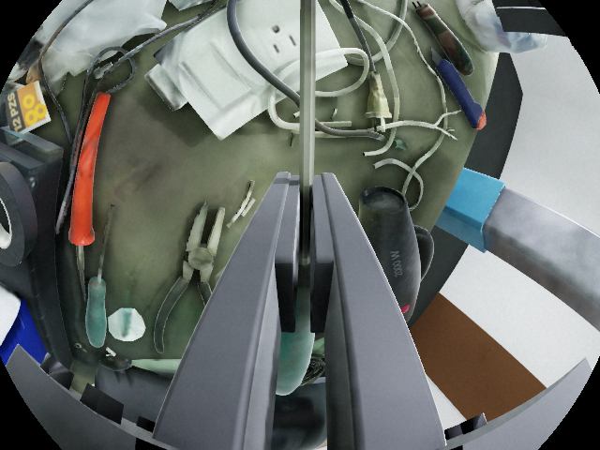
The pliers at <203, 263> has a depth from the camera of twenty centimetres.
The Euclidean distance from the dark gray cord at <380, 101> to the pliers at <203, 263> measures twenty-four centimetres.
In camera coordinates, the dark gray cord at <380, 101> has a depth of nineteen centimetres.
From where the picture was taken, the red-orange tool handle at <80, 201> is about twelve centimetres away.
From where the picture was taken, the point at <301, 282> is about seven centimetres away.
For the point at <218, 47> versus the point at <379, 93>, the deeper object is the point at <379, 93>.
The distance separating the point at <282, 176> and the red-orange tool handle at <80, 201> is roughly nineteen centimetres.
